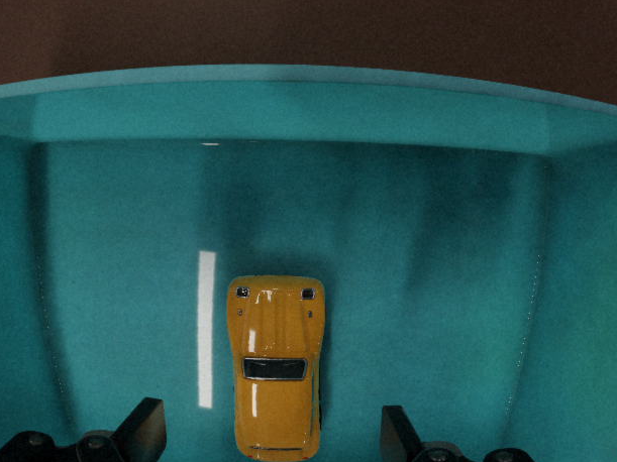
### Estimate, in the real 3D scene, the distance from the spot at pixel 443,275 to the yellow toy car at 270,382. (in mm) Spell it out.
one hundred five millimetres

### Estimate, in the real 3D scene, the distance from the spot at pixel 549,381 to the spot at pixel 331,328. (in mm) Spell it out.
one hundred twenty-nine millimetres

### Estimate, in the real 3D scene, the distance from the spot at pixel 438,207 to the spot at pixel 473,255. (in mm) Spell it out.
thirty-four millimetres

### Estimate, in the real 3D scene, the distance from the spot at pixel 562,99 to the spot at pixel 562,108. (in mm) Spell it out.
four millimetres

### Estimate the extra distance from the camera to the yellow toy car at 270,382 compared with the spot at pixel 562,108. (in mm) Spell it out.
seventy-three millimetres

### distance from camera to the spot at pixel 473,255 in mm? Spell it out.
two hundred one millimetres

